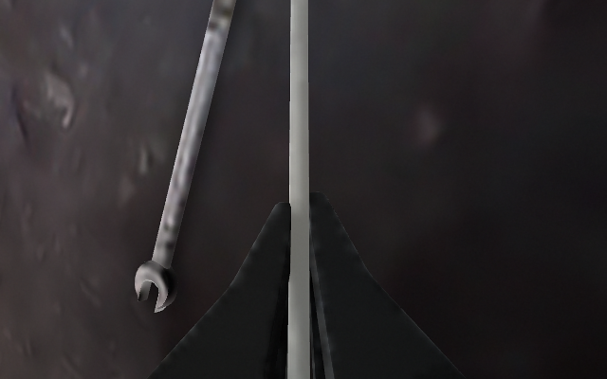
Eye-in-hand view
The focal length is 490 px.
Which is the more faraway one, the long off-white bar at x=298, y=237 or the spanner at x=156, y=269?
That's the spanner.
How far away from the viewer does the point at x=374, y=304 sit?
6.5 cm, roughly.
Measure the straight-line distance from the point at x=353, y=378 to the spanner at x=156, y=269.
Roughly 15.9 cm.
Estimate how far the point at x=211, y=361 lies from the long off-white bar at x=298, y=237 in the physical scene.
Just about 4.4 cm.
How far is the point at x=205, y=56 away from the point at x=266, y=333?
approx 13.8 cm
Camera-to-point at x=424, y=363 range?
Estimated at 5.4 cm.
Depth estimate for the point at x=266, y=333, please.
Approximately 6.3 cm.
